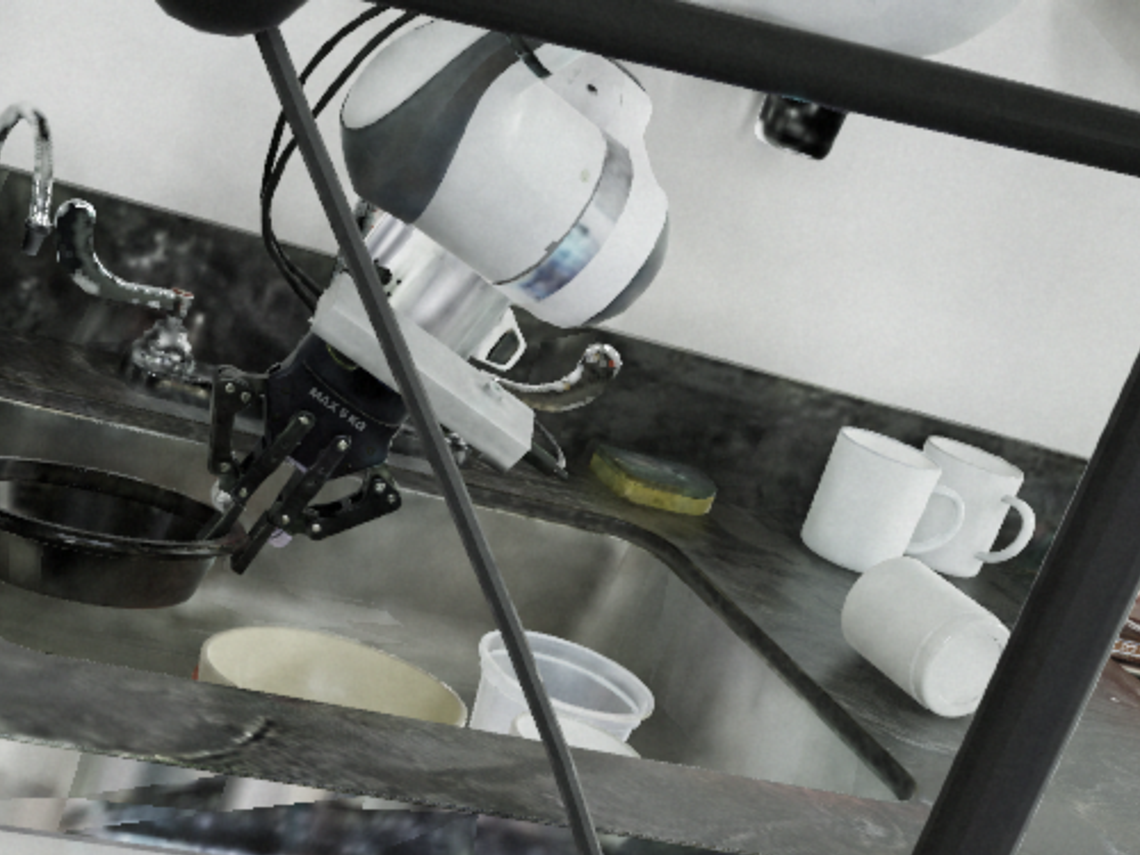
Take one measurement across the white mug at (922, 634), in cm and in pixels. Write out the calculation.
Physical span ~ 6.9 cm
Edges: (890, 679), (957, 588)
Apparent span = sqrt((957 - 890)**2 + (679 - 588)**2) = 113 px
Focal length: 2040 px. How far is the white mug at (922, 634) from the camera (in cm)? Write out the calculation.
Depth = focal length * physical span / apparent span = 2040 * 6.9 / 113 = 124.6 cm
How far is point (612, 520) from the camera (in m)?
1.413
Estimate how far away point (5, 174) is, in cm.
131.4
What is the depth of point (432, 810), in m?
0.881
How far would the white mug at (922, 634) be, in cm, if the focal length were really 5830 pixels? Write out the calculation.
Depth = focal length * physical span / apparent span = 5830 * 6.9 / 113 = 356.0 cm
